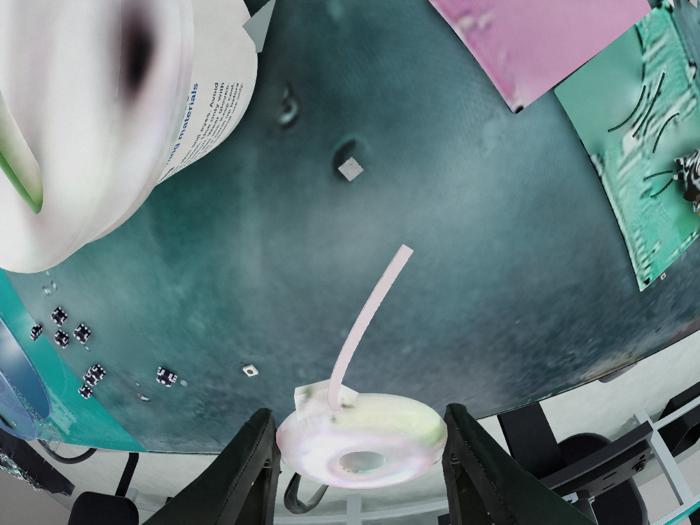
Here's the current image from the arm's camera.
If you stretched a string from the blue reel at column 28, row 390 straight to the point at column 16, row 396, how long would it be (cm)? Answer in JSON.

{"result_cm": 5.0}

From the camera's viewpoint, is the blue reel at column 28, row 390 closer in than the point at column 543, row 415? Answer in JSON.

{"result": true}

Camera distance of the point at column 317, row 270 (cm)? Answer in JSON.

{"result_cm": 12.2}

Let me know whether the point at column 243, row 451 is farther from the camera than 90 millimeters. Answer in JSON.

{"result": false}

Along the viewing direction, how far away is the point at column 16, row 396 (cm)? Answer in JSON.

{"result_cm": 14.2}

